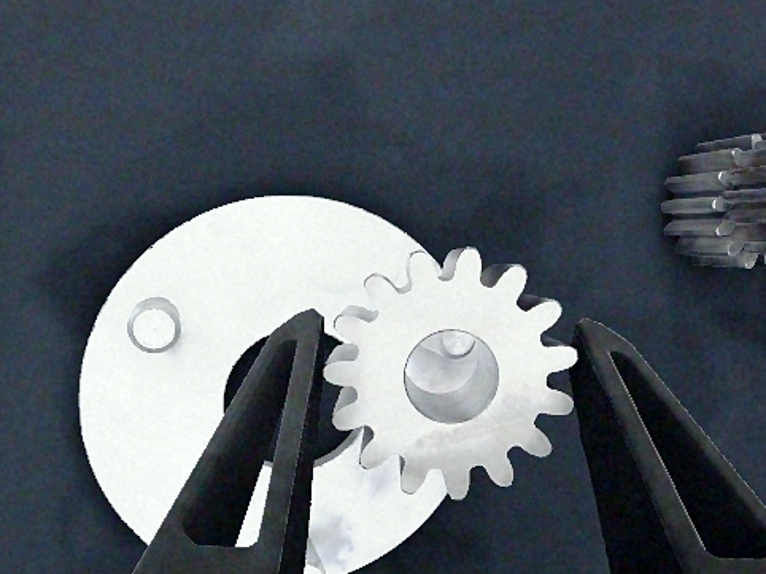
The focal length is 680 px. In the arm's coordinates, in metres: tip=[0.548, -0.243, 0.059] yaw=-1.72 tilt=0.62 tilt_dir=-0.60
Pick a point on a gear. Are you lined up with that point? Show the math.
Gear: at (755, 228)
Spot straight below the gripper: (316, 290)
Error right in the image ≈ 0.152 m
Error up in the image ≈ 0.026 m
Image right, in the arm's axes = (cos(yaw), sin(yaw)) = (cos(-1.72), sin(-1.72)) = (-0.149, -0.989)
Image up, in the arm's axes = (-sin(yaw), cos(yaw)) = (0.989, -0.149)
Move = error right * image right + error up * image up = 0.152 * (-0.149, -0.989) + 0.026 * (0.989, -0.149) = (0.003, -0.154) m
Target = tip + move = (0.548, -0.243) + (0.003, -0.154) = (0.551, -0.397) m
Length of the move = sqrt(0.003^2 + (-0.154)^2) = 0.154 m
Lined up (within 0.02 m)? 0.154 >= 0.02, so no
